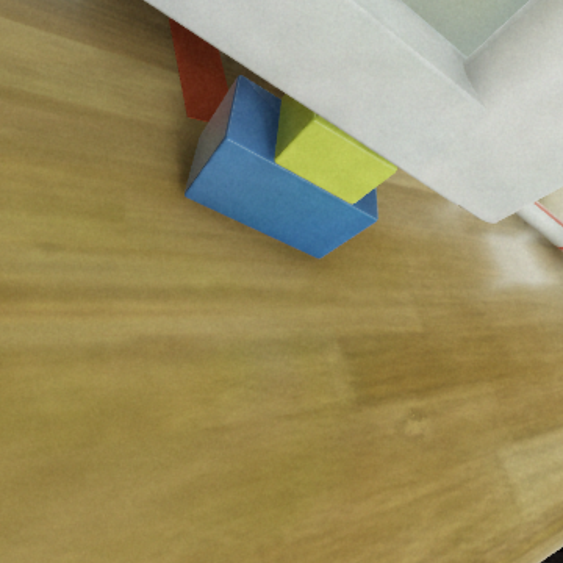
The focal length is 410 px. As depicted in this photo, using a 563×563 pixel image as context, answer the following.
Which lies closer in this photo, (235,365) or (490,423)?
(235,365)

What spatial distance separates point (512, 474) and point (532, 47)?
0.538ft

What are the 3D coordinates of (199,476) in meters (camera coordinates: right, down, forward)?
(-0.022, 0.051, 0.107)

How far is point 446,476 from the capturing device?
0.527ft

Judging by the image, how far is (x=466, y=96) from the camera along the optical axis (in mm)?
102

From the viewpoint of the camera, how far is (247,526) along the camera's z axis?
110 millimetres

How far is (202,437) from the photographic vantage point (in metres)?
0.11

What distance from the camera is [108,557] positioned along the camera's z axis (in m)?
0.09

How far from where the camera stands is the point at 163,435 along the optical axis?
0.10 meters

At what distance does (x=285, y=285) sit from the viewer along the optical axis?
15.1cm

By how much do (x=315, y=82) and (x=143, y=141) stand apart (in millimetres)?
69

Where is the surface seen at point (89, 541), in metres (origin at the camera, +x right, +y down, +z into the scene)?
(-0.043, 0.057, 0.088)

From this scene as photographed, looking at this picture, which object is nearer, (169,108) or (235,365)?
(235,365)

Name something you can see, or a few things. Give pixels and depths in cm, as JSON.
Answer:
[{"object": "blue toy block", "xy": [272, 185], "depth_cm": 13.1}]

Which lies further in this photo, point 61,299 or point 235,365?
point 235,365

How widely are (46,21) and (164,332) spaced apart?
0.392 feet

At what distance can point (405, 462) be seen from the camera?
0.15 meters

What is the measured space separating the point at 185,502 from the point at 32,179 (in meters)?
0.10
